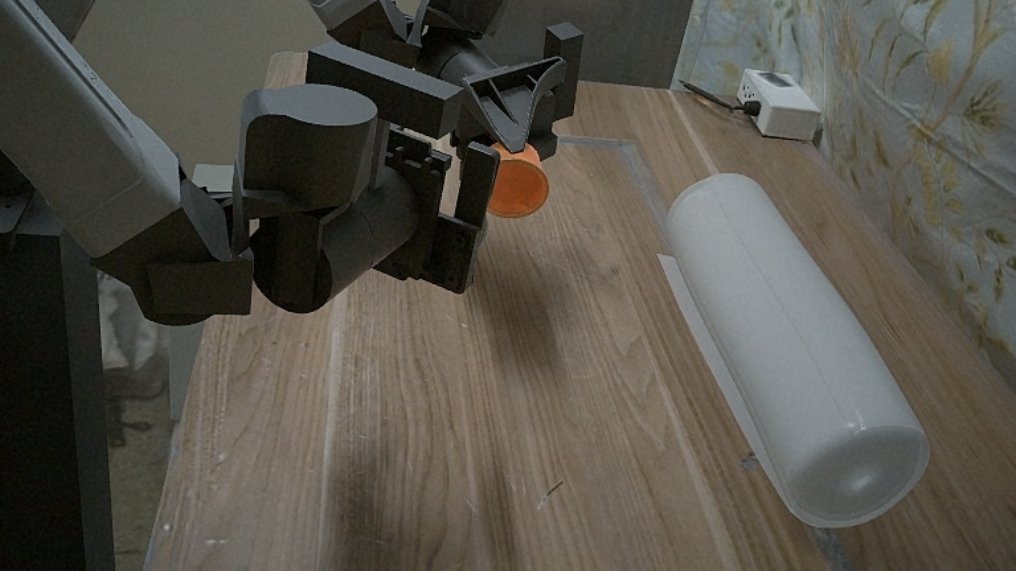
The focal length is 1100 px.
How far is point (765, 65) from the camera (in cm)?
169.5
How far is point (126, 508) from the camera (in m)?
1.94
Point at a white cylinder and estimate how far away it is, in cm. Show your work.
Position in the image: (719, 230)
Edge pixels: (719, 387), (851, 312)
Size in pixels = sqrt((851 - 719)^2 + (387 - 312)^2) = 152 px
True size: about 13.1 cm
Depth = focal length * true size / size in pixels = 1100 * 13.1 / 152 = 94.8 cm
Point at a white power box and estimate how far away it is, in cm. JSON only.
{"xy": [793, 120], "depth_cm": 147.4}
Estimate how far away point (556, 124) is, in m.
1.43
